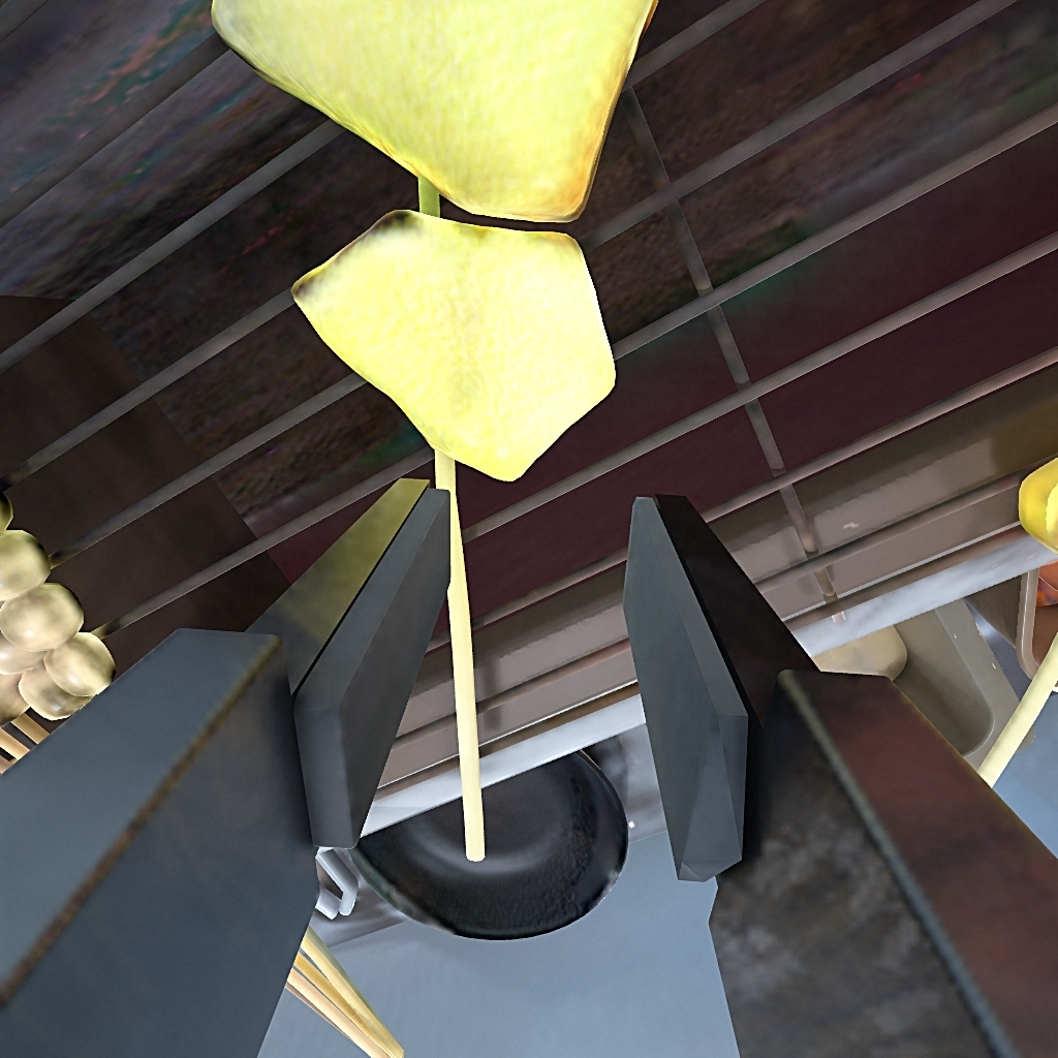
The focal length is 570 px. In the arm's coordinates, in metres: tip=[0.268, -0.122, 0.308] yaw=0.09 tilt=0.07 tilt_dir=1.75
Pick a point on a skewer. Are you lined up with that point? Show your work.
Skewer: pixel (313, 995)
Where the gripper would land: (553, 384)
Offset right in the picture ≈ -0.063 m
Offset up in the picture ≈ -0.175 m
Picture right, in the arm's axes = (cos(yaw), sin(yaw)) = (cos(0.09), sin(0.09)) = (0.996, 0.090)
Picture up, in the arm's axes = (-sin(yaw), cos(yaw)) = (-0.090, 0.996)
Move = offset right × picture right + offset up × picture up = -0.063 × (0.996, 0.090) + (-0.175) × (-0.090, 0.996) = (-0.047, -0.180) m
Target = tip + move = (0.268, -0.122) + (-0.047, -0.180) = (0.221, -0.302) m
Length of the move = √((-0.047)² + (-0.180)²) = 0.186 m
Lined up (within 0.02 m)? 0.186 ≥ 0.02, so no
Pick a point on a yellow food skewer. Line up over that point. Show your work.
Yellow food skewer: pixel (997, 765)
Where the gripper would land: (553, 384)
Offset right in the picture ≈ 0.111 m
Offset up in the picture ≈ -0.064 m
Picture right, in the arm's axes = (cos(yaw), sin(yaw)) = (cos(0.09), sin(0.09)) = (0.996, 0.090)
Picture up, in the arm's axes = (-sin(yaw), cos(yaw)) = (-0.090, 0.996)
Move = offset right × picture right + offset up × picture up = 0.111 × (0.996, 0.090) + (-0.064) × (-0.090, 0.996) = (0.116, -0.054) m
Target = tip + move = (0.268, -0.122) + (0.116, -0.054) = (0.384, -0.176) m
Length of the move = √(0.116² + (-0.054)²) = 0.128 m
Lined up before the move (within 0.02 m)? 0.128 ≥ 0.02, so no
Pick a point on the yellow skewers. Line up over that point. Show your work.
Yellow skewers: pixel (516, 104)
Where the gripper would land: (553, 384)
Offset right in the picture ≈ -0.008 m
Offset up in the picture ≈ 0.060 m
Picture right, in the arm's axes = (cos(yaw), sin(yaw)) = (cos(0.09), sin(0.09)) = (0.996, 0.090)
Picture up, in the arm's axes = (-sin(yaw), cos(yaw)) = (-0.090, 0.996)
Move = offset right × picture right + offset up × picture up = -0.008 × (0.996, 0.090) + 0.060 × (-0.090, 0.996) = (-0.013, 0.059) m
Target = tip + move = (0.268, -0.122) + (-0.013, 0.059) = (0.255, -0.063) m
Length of the move = √((-0.013)² + 0.059²) = 0.060 m
Lined up before the move (within 0.02 m)? 0.060 ≥ 0.02, so no
